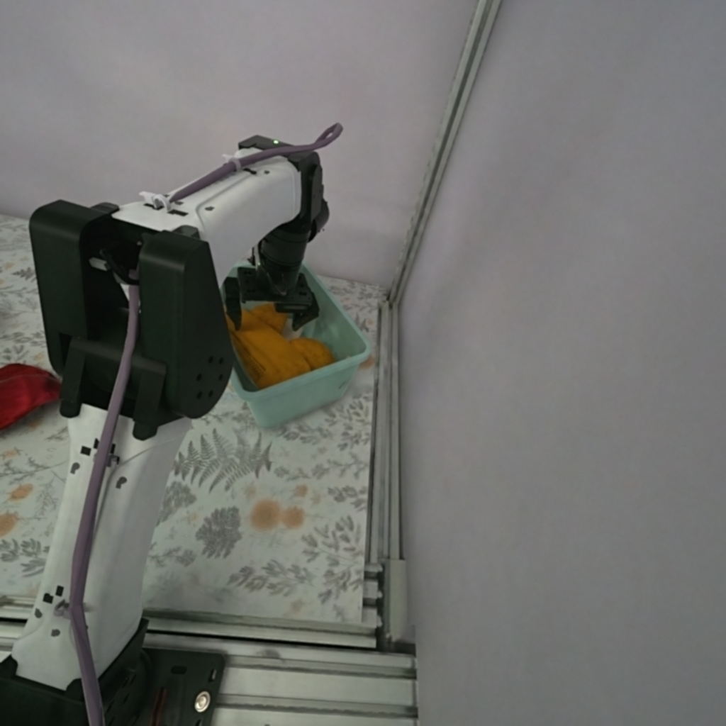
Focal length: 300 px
[request] How far into the scene is the surface at 405,53, counting from the camera?
[reply] about 49.7 centimetres
[request] Assess if the surface at 12,247 is at a larger distance from the camera than the surface at 228,583.
[reply] yes
[request] From this vantage point, how far off is the surface at 378,80?
[reply] about 52.4 centimetres
[request] Distance from the surface at 378,80 to the surface at 405,53?
[reply] about 5.5 centimetres
[request] Pick the nearer of the surface at 556,483 and the surface at 218,403.
[reply] the surface at 556,483
